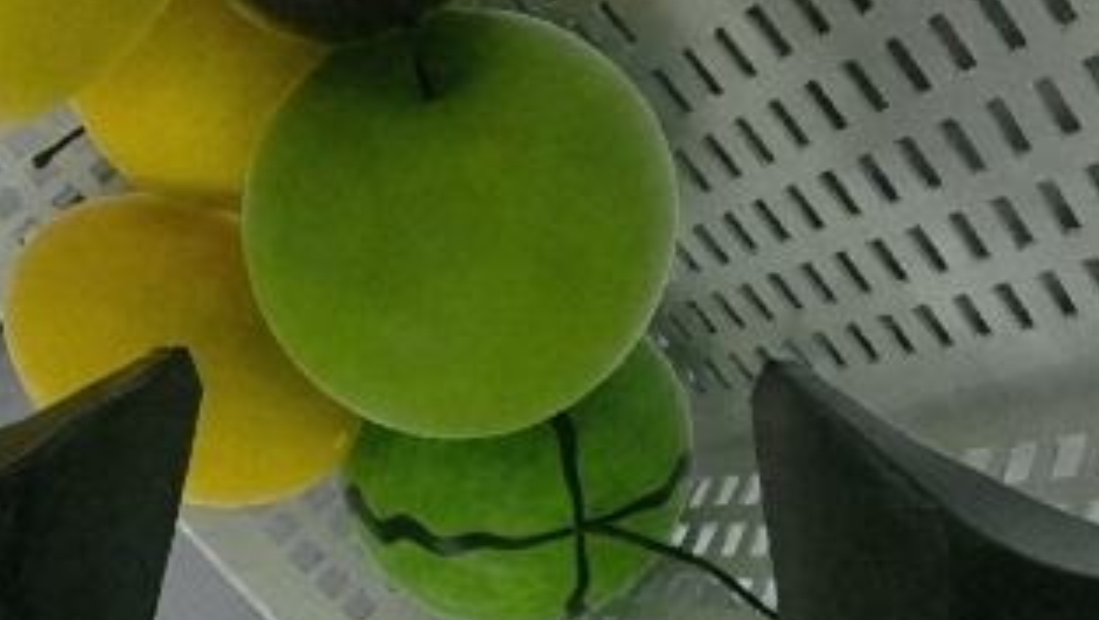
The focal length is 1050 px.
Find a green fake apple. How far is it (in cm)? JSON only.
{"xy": [421, 295], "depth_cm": 15.5}
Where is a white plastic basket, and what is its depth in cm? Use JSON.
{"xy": [1072, 387], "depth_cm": 16.6}
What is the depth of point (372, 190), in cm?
15.6
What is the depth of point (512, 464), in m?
0.205
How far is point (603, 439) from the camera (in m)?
0.210
